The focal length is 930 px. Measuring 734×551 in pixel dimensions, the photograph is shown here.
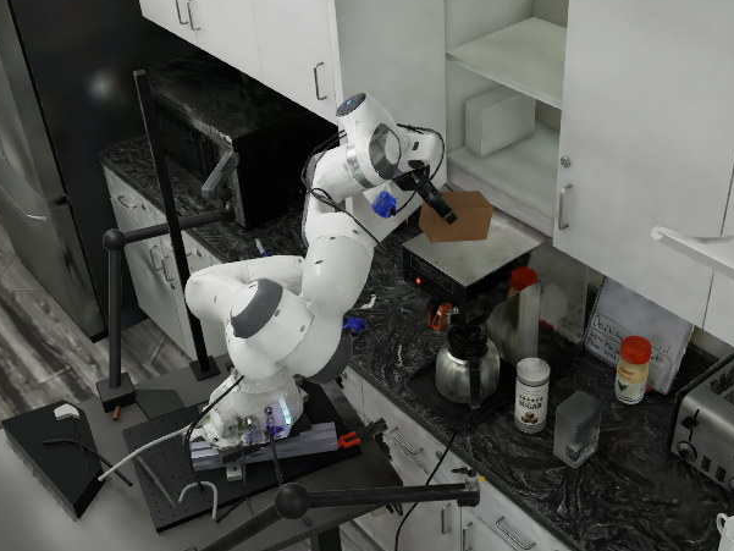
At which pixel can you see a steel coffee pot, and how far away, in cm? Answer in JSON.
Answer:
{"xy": [462, 373], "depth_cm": 229.4}

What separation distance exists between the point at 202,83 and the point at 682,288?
1903mm

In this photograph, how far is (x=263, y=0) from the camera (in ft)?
8.784

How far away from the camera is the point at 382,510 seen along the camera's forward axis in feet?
6.767

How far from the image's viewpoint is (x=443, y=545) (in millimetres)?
2572

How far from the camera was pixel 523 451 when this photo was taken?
87.81 inches

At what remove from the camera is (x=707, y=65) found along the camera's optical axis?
62.48 inches

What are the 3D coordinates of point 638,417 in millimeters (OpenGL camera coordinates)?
(668, -349, -2296)

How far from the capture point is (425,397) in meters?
2.370

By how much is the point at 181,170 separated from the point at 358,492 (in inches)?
82.73

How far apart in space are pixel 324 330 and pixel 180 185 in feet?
6.371

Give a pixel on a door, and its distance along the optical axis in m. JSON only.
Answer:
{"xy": [230, 42], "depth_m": 2.949}

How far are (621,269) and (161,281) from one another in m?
2.115

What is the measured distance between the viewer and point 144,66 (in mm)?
3568

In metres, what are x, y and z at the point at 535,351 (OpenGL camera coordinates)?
(0.424, -0.190, -2.348)

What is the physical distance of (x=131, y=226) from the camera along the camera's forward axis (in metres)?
3.631

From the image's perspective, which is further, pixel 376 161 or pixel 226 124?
pixel 226 124

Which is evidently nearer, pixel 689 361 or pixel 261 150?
pixel 689 361

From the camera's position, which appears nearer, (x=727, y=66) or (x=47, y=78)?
(x=727, y=66)
